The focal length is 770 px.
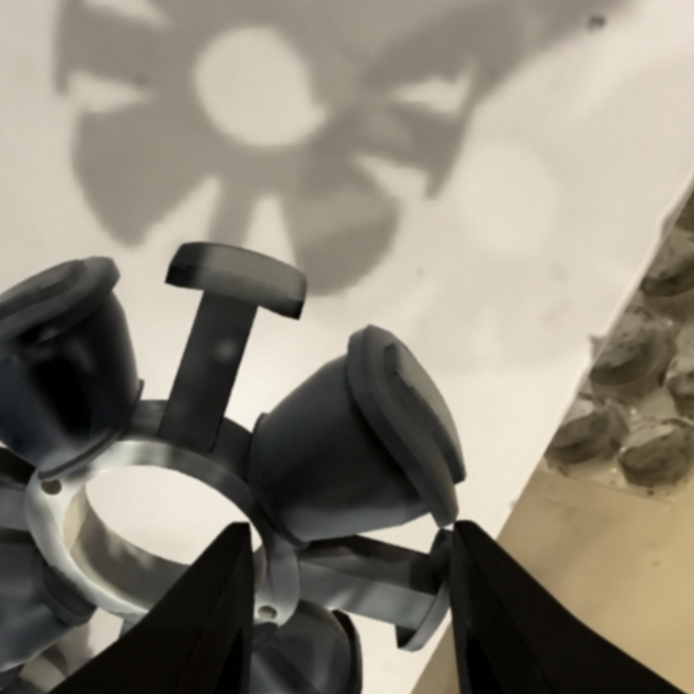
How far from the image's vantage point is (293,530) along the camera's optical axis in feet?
0.354

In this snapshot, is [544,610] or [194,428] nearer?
[544,610]

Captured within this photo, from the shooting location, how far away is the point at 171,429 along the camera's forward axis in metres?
0.106

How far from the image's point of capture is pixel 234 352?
0.332 ft

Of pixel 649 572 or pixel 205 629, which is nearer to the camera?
pixel 205 629

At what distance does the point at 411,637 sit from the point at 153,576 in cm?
4.4

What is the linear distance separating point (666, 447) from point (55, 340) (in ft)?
3.305

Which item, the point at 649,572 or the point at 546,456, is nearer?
the point at 546,456

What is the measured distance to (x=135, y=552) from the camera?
13.0 centimetres

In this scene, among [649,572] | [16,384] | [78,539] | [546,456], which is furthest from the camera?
[649,572]

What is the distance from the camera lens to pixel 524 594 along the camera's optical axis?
0.086 m

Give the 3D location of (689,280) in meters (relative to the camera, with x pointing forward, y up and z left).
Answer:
(0.864, 0.075, -0.385)

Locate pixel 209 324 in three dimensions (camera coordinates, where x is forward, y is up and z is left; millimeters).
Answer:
(99, 3, 18)

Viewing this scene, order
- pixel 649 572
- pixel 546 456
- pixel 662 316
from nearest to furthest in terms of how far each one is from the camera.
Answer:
pixel 662 316 < pixel 546 456 < pixel 649 572

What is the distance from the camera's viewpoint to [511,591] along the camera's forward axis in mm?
87

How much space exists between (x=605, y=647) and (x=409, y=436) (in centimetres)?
3.5

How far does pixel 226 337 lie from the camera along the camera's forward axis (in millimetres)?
100

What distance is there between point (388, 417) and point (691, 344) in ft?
3.010

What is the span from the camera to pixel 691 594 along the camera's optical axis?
1.423m

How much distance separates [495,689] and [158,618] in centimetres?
4.6

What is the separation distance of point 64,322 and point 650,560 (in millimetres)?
1463

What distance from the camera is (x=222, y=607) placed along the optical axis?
0.088 metres

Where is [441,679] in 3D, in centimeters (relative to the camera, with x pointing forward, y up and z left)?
(150.2, -64.8, -18.4)
